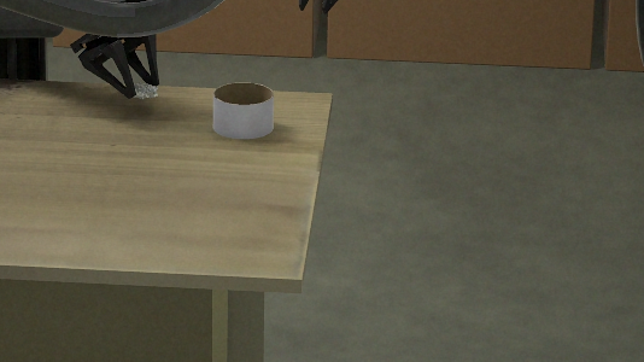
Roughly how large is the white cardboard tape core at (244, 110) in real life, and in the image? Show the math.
Physical size ≈ 7.9 cm
Opposite edges: (213, 110), (273, 110)
Apparent size = 273 - 213 = 60 px
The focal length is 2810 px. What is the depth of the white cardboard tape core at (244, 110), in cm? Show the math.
Depth = focal length * physical size / apparent size = 2810 * 7.9 / 60 = 370.0 cm
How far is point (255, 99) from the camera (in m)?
3.74
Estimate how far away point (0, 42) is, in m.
4.32
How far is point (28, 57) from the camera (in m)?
4.33
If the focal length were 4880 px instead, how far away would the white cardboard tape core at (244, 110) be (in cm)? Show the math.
Depth = focal length * physical size / apparent size = 4880 * 7.9 / 60 = 642.5 cm
